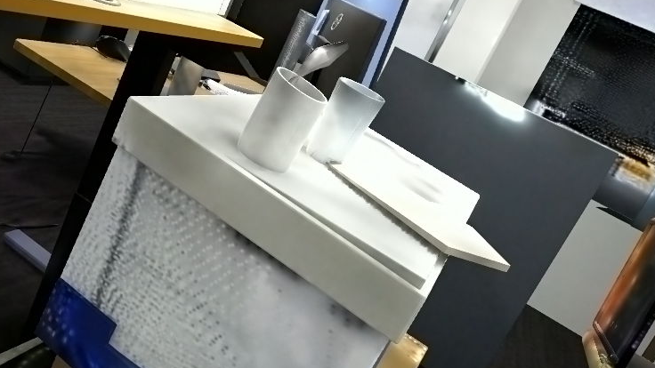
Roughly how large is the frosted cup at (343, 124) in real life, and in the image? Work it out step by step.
Physical size ≈ 10.9 cm
Edge pixels: (324, 165), (363, 86)
Size in pixels = √((363 - 324)² + (165 - 86)²) = 88 px
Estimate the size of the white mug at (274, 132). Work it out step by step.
Physical size ≈ 10.1 cm
Edge pixels: (257, 164), (305, 80)
Size in pixels = √((305 - 257)² + (164 - 80)²) = 97 px
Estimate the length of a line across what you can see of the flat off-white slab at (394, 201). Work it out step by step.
Physical size ≈ 22.1 cm
Edge pixels: (329, 162), (507, 269)
Size in pixels = √((507 - 329)² + (269 - 162)²) = 208 px
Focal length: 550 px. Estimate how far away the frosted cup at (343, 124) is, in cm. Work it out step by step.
Distance from the camera = focal length × physical size / size in pixels = 550 × 10.9 / 88 = 68.1 cm
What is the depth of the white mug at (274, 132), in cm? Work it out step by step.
Distance from the camera = focal length × physical size / size in pixels = 550 × 10.1 / 97 = 57.3 cm
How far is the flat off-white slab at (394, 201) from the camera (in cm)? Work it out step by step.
Distance from the camera = focal length × physical size / size in pixels = 550 × 22.1 / 208 = 58.4 cm
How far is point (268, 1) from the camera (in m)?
1.503
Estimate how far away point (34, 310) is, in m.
1.280
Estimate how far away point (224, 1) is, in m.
1.185
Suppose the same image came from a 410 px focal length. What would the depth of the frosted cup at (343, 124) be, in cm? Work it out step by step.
Distance from the camera = focal length × physical size / size in pixels = 410 × 10.9 / 88 = 50.8 cm
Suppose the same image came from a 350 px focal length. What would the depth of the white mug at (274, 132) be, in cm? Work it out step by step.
Distance from the camera = focal length × physical size / size in pixels = 350 × 10.1 / 97 = 36.4 cm
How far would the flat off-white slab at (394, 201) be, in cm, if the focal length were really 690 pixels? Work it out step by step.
Distance from the camera = focal length × physical size / size in pixels = 690 × 22.1 / 208 = 73.3 cm
